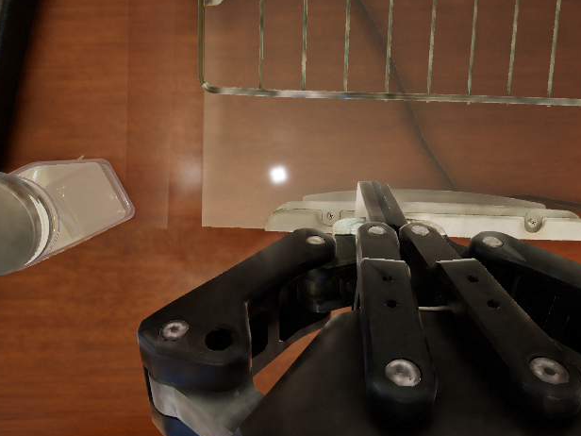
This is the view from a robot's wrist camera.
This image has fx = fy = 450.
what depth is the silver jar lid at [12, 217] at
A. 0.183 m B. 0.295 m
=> A. 0.183 m
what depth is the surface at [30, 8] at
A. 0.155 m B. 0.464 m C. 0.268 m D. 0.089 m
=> C. 0.268 m
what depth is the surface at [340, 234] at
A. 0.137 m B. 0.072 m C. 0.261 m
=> A. 0.137 m
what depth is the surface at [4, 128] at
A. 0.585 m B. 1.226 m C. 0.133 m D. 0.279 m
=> D. 0.279 m
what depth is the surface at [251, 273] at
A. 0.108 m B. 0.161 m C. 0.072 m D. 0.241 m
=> A. 0.108 m
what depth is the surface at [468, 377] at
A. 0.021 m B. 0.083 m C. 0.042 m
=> B. 0.083 m
